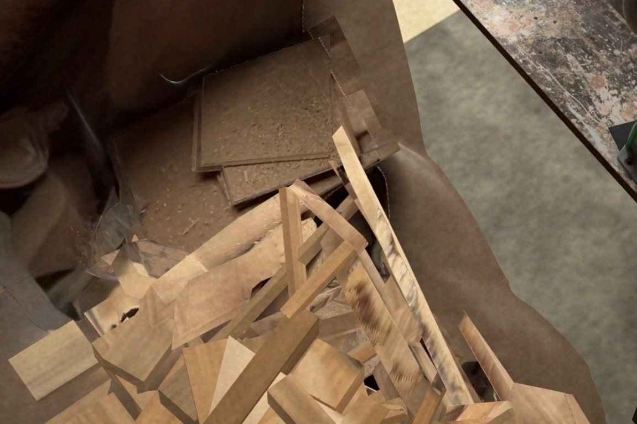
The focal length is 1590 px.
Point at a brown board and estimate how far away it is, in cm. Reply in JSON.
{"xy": [279, 94], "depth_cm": 283.9}
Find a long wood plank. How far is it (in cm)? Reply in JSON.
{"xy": [342, 144], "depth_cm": 237.2}
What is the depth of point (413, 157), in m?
3.002
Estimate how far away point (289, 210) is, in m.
2.369
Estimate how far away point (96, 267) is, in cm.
263.5
